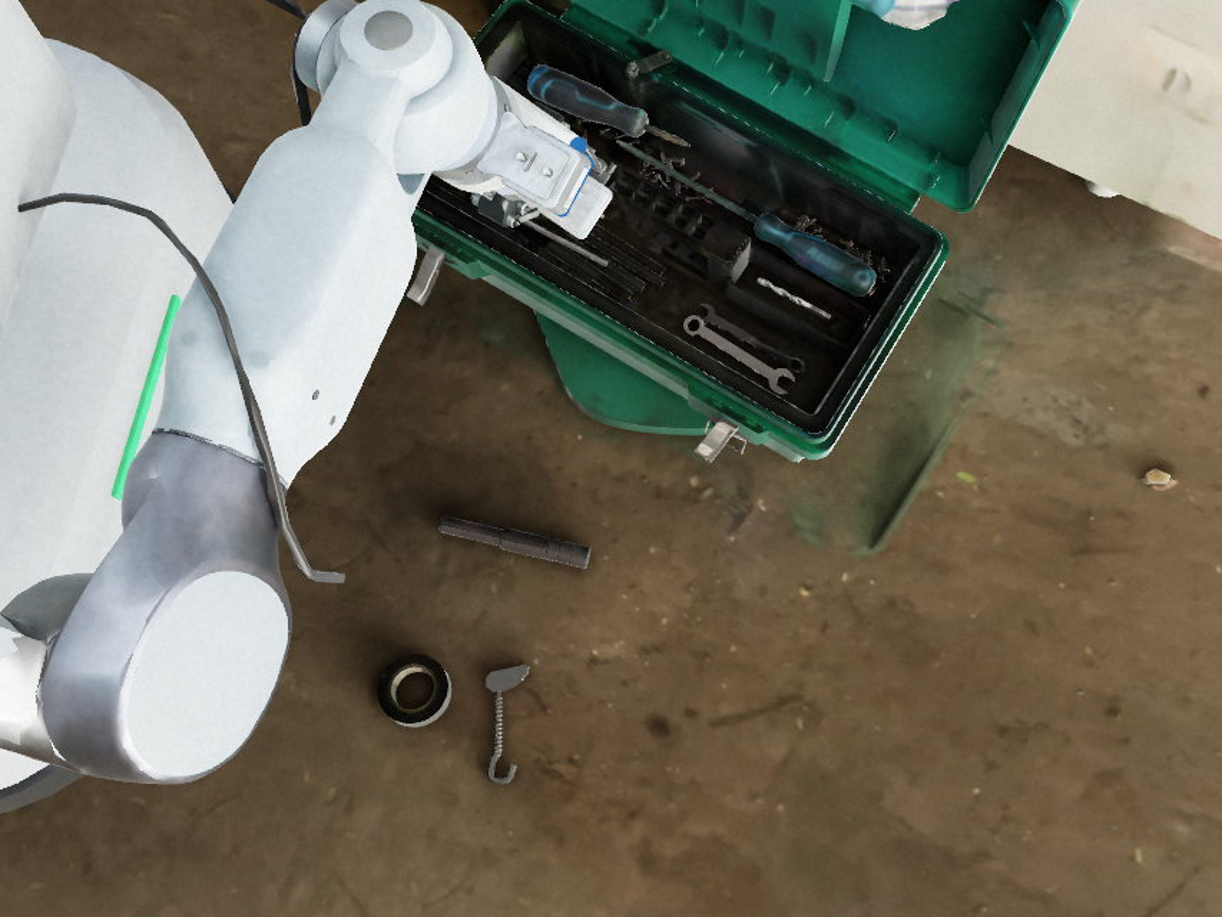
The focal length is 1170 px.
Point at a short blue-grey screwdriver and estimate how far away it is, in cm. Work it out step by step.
Pixel: (585, 102)
Edge pixels: (528, 77), (688, 143)
Span in the image = sqrt((688 - 528)^2 + (143 - 77)^2) = 173 px
True span: about 15.3 cm
Depth = focal length * true span / span in the image = 1170 * 15.3 / 173 = 103.5 cm
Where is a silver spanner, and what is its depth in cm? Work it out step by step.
Pixel: (732, 348)
Edge pixels: (687, 318), (777, 378)
Span in the image = sqrt((777 - 687)^2 + (378 - 318)^2) = 108 px
True span: about 9.5 cm
Depth = focal length * true span / span in the image = 1170 * 9.5 / 108 = 102.9 cm
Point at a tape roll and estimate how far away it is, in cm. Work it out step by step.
Pixel: (416, 717)
Edge pixels: (389, 664), (440, 716)
Span in the image = sqrt((440 - 389)^2 + (716 - 664)^2) = 73 px
True span: about 6.1 cm
Depth = focal length * true span / span in the image = 1170 * 6.1 / 73 = 97.8 cm
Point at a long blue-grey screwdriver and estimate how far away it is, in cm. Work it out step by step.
Pixel: (815, 252)
Edge pixels: (624, 141), (872, 287)
Span in the image = sqrt((872 - 624)^2 + (287 - 141)^2) = 288 px
True span: about 25.7 cm
Depth = focal length * true span / span in the image = 1170 * 25.7 / 288 = 104.4 cm
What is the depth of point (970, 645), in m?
1.02
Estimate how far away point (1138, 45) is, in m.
0.92
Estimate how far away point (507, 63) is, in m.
1.06
